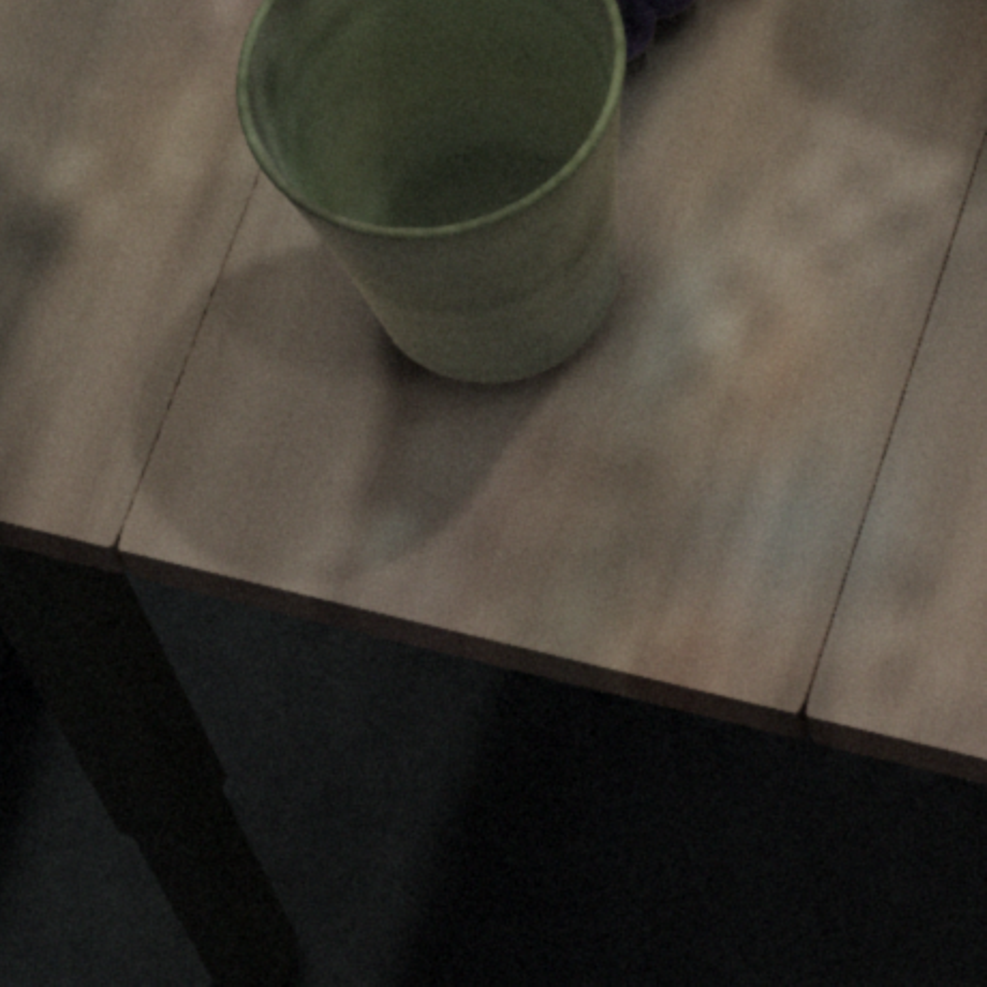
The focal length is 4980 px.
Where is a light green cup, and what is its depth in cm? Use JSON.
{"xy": [498, 247], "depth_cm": 96.7}
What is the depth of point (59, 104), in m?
1.094
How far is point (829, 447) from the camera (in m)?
1.012
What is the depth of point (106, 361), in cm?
105.9
